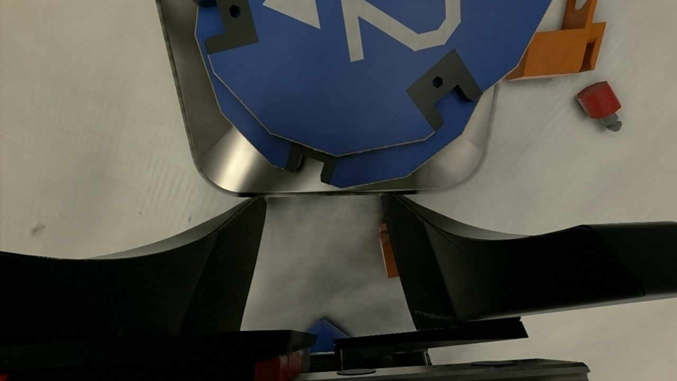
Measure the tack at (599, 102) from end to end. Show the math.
Physical size ≈ 3.2 cm
Endpoints: (589, 85), (617, 131)
Apparent size = √((617 − 589)² + (131 − 85)²) = 54 px
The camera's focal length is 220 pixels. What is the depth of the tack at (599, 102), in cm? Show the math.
Distance from the camera = focal length × physical size ÷ apparent size = 220 × 3.2 ÷ 54 = 13.0 cm
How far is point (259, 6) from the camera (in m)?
0.076
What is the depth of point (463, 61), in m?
0.080
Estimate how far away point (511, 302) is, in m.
0.050
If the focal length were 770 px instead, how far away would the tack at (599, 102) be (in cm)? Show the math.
Distance from the camera = focal length × physical size ÷ apparent size = 770 × 3.2 ÷ 54 = 45.6 cm
